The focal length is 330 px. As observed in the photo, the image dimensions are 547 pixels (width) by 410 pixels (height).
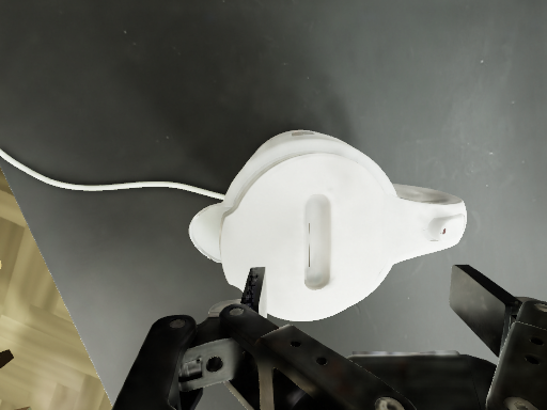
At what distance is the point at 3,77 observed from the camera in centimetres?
38.4

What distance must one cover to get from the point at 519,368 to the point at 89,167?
438 mm

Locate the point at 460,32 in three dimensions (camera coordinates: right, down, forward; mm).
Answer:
(195, -179, 342)

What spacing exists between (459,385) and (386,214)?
139 millimetres

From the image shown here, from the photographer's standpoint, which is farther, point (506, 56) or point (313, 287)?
point (506, 56)

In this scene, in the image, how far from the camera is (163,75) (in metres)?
0.371

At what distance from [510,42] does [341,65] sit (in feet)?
0.568

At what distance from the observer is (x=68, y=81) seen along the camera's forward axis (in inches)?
14.95

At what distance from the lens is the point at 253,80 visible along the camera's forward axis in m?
0.366

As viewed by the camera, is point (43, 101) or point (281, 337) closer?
point (281, 337)

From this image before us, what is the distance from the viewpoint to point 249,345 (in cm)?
9.4

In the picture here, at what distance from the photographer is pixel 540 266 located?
1.275ft

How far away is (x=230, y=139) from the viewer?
38.1 centimetres

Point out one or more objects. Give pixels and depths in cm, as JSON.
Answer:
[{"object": "white electric kettle", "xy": [307, 224], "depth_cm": 20.3}, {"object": "white kettle power cord", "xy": [4, 156], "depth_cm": 39.8}]

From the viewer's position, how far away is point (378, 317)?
41.7 centimetres

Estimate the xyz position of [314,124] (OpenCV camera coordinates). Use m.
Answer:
(0.046, -0.091, 0.371)

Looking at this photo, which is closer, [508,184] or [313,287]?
[313,287]

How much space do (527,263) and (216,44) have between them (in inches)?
17.28
